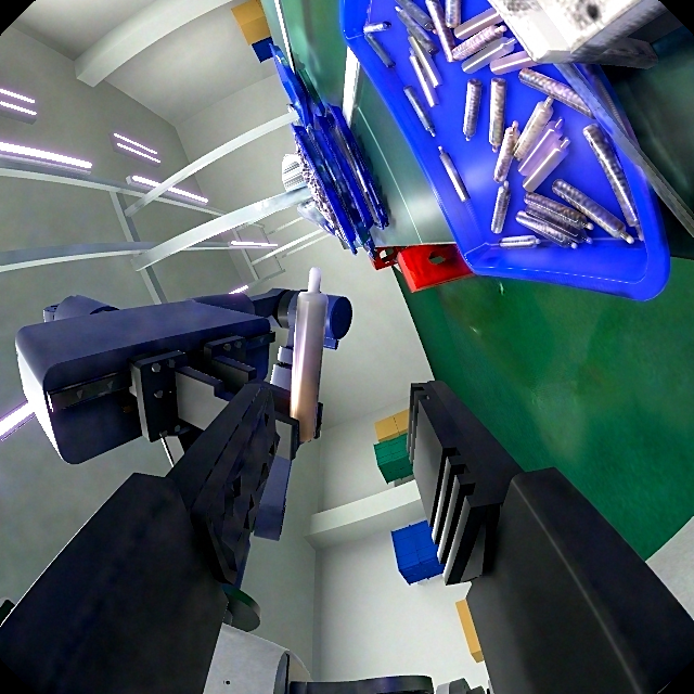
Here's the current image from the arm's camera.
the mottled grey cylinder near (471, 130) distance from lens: 211 mm
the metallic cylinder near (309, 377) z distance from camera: 112 mm
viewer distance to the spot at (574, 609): 14 mm
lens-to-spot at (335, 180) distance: 691 mm
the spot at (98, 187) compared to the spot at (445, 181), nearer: the spot at (445, 181)
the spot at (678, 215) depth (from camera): 73 mm
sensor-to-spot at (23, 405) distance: 519 mm
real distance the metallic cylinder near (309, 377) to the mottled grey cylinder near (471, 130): 244 mm
